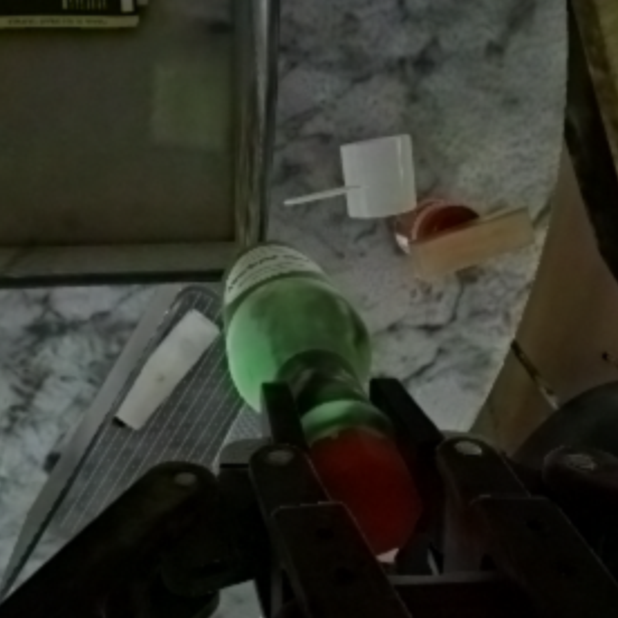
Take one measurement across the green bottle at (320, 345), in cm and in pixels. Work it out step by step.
True size ≈ 4.6 cm
Opposite edges: (230, 369), (369, 332)
Apparent size = √((369 - 230)² + (369 - 332)²) = 144 px
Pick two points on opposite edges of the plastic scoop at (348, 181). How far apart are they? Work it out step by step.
True size ≈ 4.9 cm
Opposite edges: (345, 143), (352, 216)
Apparent size = √((352 - 345)² + (216 - 143)²) = 73 px
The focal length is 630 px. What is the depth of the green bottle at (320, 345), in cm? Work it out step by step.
Depth = focal length × true size / apparent size = 630 × 4.6 / 144 = 20.1 cm
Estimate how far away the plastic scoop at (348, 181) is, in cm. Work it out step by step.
Depth = focal length × true size / apparent size = 630 × 4.9 / 73 = 42.3 cm
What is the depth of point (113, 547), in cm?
9.5
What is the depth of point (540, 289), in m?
1.295
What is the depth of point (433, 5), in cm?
42.9
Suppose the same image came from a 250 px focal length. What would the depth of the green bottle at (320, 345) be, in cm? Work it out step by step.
Depth = focal length × true size / apparent size = 250 × 4.6 / 144 = 8.0 cm
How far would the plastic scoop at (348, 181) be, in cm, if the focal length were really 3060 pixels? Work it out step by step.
Depth = focal length × true size / apparent size = 3060 × 4.9 / 73 = 205.4 cm
